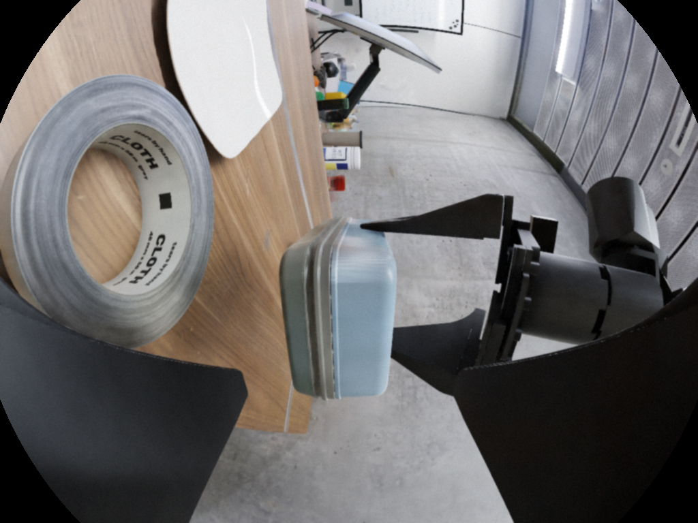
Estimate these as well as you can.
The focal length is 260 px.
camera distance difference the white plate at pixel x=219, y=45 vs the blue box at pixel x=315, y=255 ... 8.3 cm
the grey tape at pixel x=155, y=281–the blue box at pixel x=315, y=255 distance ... 9.8 cm
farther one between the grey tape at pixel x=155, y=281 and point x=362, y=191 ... Point x=362, y=191
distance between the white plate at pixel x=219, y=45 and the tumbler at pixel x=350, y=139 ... 112.3 cm
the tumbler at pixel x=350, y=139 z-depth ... 121.7 cm
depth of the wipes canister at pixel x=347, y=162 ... 105.9 cm
